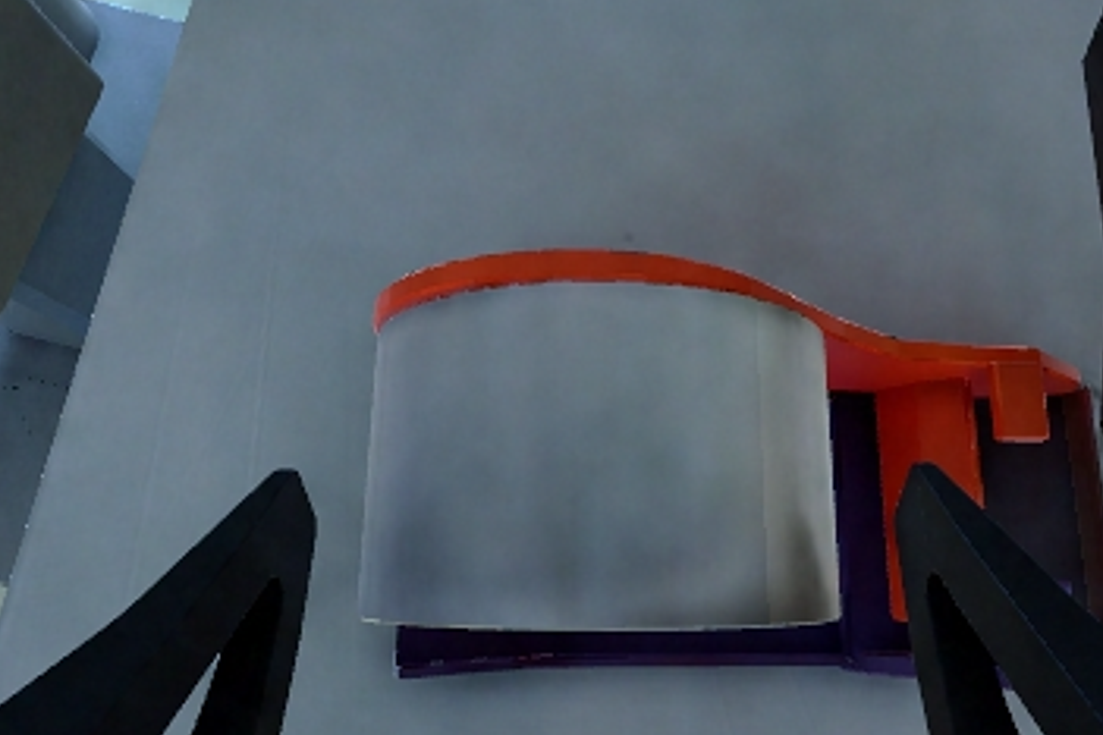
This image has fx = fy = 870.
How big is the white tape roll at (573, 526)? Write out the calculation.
Real size ≈ 7.6 cm
Edges: (368, 455), (828, 455)
Apparent size = 828 - 368 = 460 px
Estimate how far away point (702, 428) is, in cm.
12.8
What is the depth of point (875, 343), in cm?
17.4
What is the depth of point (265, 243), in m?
0.223
